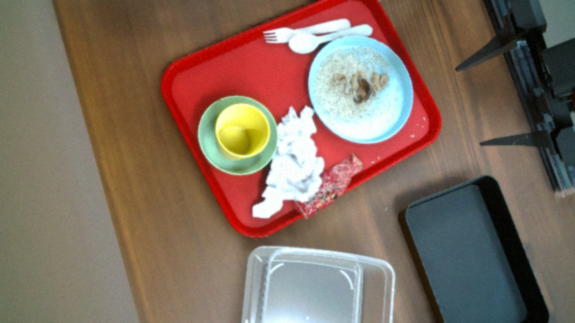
Operator: Is the black bin seen at (488, 245) less than 1.4 meters from the camera?
Robot: yes
Operator: camera to the light blue plate seen at (404, 106) distance pls
Use m. Digits only.
Robot: 0.898
Operator: How far does the camera sit from the white crumpled napkin seen at (296, 144) (m)? Digits only.
Robot: 0.810
